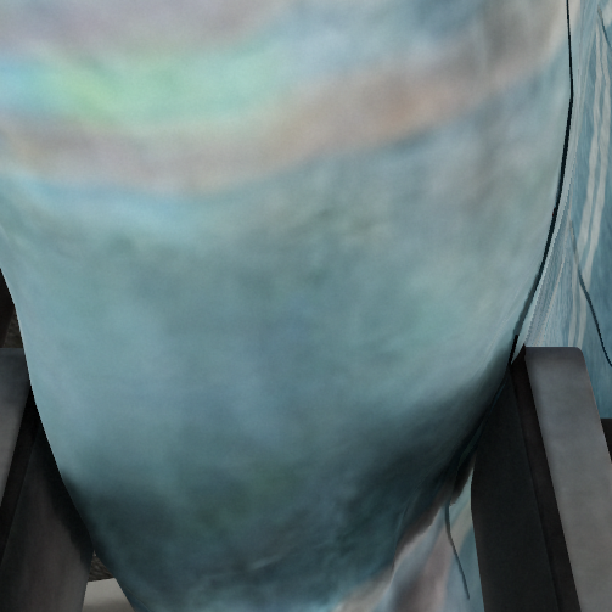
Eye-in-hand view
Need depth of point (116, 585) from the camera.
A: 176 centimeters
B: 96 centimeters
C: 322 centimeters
A
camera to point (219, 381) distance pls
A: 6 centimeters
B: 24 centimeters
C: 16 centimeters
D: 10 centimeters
A
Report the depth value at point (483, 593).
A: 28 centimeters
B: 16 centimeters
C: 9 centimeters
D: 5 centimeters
C
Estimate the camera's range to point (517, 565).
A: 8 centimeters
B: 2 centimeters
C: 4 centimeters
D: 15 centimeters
A
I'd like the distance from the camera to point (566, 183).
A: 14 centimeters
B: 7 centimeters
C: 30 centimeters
B
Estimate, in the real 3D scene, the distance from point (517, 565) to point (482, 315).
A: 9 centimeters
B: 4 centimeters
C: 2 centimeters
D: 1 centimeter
C
